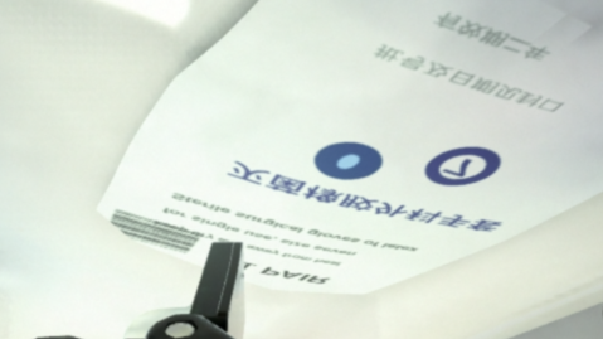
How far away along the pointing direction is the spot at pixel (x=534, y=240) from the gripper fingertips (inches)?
3.7 inches
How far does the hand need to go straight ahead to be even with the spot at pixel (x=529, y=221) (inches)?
2.6 inches
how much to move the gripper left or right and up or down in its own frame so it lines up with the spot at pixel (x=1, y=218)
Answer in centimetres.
14.0 centimetres left, 2.0 centimetres down
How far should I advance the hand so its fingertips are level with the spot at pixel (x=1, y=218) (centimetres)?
7.8 centimetres
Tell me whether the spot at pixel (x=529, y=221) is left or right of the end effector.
Right
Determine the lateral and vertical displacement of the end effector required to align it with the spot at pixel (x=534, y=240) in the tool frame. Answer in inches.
2.6 inches right, 1.4 inches down
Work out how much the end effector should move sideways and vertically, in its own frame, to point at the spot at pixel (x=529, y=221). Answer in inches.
2.0 inches right, 0.7 inches down
